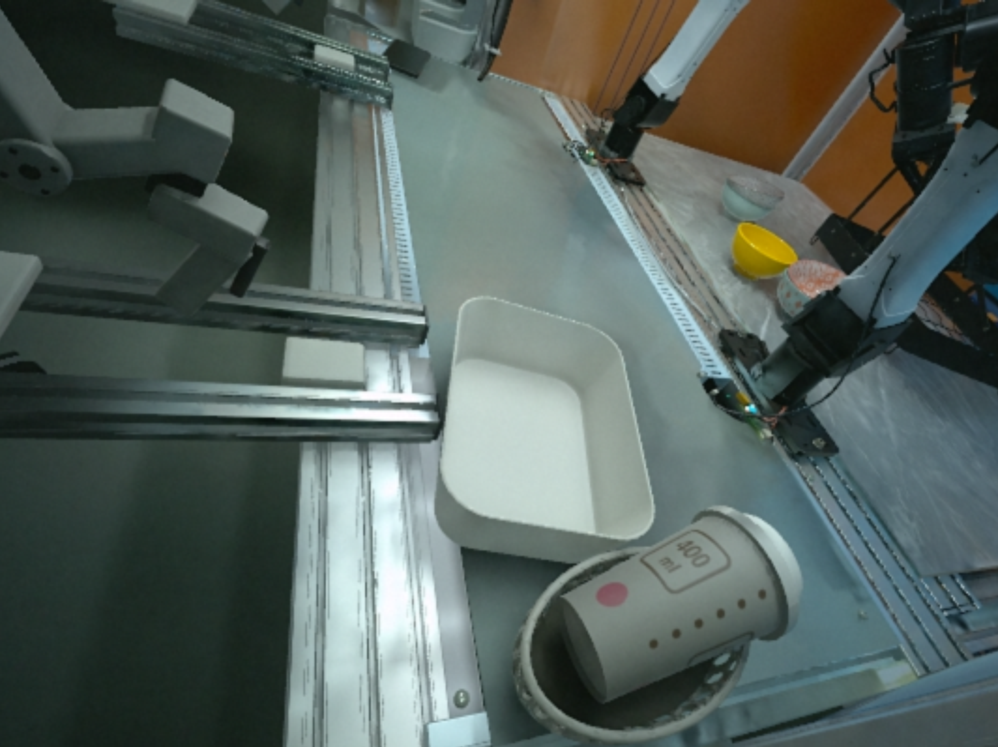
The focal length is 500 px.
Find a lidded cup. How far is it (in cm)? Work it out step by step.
Position in the image: (660, 592)
Edge pixels: (563, 639), (793, 554)
Span in the image = sqrt((793 - 563)^2 + (639 - 554)^2) = 245 px
Actual span: about 14.6 cm
Depth = focal length * actual span / span in the image = 500 * 14.6 / 245 = 29.8 cm
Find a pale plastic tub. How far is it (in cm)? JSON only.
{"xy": [521, 401], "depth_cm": 48.2}
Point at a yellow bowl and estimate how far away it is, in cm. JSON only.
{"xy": [755, 257], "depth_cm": 81.4}
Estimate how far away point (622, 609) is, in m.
0.269
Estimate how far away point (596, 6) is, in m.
1.094
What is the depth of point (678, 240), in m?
0.882
